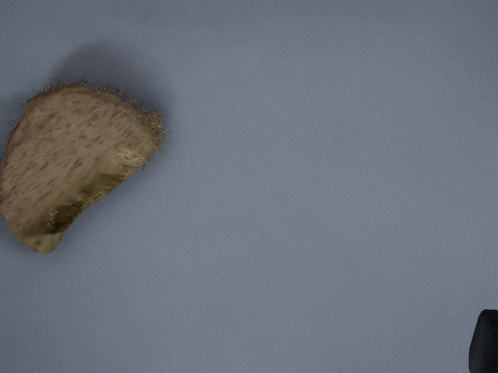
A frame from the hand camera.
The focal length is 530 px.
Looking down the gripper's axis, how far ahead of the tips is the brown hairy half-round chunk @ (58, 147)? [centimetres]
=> ~16.0 centimetres
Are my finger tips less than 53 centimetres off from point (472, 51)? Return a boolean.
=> True
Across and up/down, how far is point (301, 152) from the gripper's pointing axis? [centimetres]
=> Right by 4.2 centimetres; down by 5.1 centimetres
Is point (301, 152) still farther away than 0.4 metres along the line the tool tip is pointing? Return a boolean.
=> False
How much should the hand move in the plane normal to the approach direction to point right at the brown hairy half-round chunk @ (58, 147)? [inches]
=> Left by 3.1 inches; down by 1.2 inches
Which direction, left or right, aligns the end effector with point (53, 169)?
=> Left
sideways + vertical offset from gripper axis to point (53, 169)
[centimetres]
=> Left by 8.3 centimetres; down by 4.1 centimetres
